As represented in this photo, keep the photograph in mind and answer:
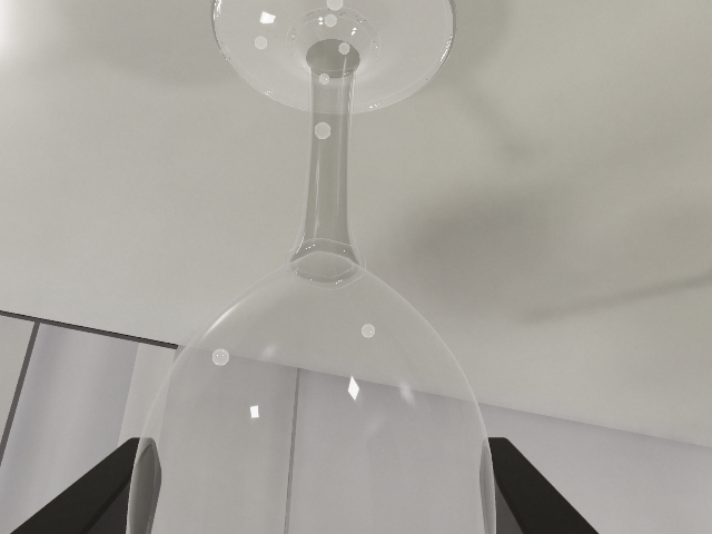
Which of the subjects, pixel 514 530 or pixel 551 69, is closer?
pixel 514 530

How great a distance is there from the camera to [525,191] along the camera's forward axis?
0.281 metres

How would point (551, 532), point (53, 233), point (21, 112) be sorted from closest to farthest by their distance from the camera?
point (551, 532) < point (21, 112) < point (53, 233)

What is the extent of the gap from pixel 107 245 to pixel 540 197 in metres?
0.165

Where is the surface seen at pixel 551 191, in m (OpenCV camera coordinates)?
(0.068, -0.026, 0.281)

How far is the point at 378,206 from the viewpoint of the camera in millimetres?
290

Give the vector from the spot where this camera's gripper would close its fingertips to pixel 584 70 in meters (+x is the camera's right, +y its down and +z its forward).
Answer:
(0.071, -0.089, 0.094)

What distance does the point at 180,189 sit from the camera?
286 mm

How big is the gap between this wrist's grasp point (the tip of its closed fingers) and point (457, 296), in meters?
0.207

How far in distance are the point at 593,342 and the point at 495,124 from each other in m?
0.156

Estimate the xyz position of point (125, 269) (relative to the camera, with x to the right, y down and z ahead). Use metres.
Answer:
(-0.093, 0.001, 0.330)

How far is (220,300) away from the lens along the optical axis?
349mm

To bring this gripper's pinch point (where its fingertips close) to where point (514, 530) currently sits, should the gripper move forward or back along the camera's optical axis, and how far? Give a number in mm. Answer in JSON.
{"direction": "back", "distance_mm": 27}

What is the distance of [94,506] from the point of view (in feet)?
0.380

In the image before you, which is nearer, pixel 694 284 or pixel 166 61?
pixel 166 61

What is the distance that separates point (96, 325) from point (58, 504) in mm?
264

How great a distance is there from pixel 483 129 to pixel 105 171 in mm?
129

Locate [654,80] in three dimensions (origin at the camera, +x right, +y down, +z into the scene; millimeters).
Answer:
(88, -55, 236)

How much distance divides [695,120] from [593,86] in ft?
0.123

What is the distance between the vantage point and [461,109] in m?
0.249

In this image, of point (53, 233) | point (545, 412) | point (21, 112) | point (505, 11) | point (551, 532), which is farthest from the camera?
point (545, 412)

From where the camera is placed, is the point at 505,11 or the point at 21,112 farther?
the point at 21,112

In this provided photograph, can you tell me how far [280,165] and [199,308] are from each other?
106mm

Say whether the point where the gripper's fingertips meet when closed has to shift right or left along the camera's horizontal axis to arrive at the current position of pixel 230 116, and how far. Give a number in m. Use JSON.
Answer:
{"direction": "left", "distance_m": 0.034}

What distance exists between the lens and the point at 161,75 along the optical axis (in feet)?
0.789

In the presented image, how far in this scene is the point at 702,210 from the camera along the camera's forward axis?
0.941 ft

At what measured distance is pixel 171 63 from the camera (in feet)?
0.777
